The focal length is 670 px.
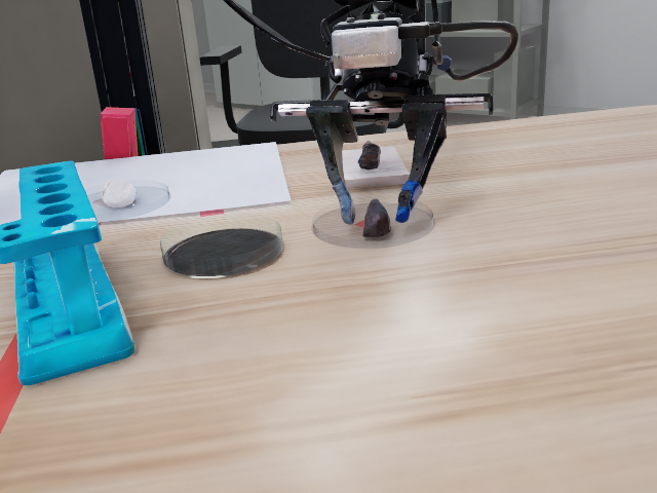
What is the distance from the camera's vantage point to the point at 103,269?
1.408 ft

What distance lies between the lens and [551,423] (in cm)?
28.8

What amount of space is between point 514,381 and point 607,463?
0.203 ft

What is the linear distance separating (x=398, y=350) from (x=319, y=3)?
7.002ft

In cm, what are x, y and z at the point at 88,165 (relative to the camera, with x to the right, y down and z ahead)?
(-26.1, -8.8, 72.8)

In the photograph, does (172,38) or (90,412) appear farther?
(172,38)

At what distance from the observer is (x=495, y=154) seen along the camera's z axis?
669 mm

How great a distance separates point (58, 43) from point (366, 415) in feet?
3.845

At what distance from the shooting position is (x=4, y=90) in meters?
1.267

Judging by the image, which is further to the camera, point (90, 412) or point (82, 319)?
point (82, 319)

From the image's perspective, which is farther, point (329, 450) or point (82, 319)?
point (82, 319)

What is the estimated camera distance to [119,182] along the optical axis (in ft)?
1.926

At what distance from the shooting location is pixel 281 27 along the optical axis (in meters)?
2.328

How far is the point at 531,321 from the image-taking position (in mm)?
367

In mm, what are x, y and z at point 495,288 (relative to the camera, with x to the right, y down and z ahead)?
(101, 25, 407)

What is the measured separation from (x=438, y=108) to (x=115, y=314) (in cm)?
25.4

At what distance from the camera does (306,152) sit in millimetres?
726

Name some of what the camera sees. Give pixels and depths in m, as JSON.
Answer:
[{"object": "blue test tube rack", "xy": [48, 250], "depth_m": 0.334}, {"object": "white mineral", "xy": [115, 194], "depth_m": 0.581}, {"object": "white paper sheet", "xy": [190, 193], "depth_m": 0.612}, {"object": "dark mineral", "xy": [370, 151], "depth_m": 0.614}, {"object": "petri dish", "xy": [227, 245], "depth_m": 0.489}]
